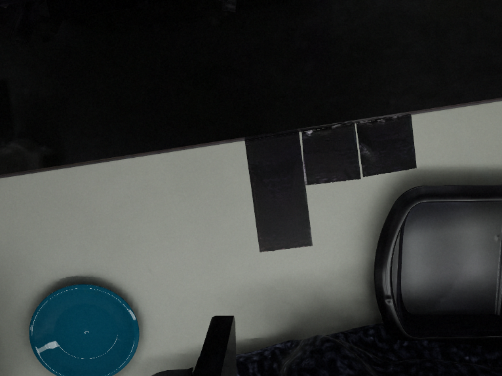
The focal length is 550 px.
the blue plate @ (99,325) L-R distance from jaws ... left by 0.199 m
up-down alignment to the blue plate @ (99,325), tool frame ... down by 0.153 m
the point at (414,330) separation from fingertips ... 0.370 m
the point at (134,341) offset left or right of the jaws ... left by 0.166 m
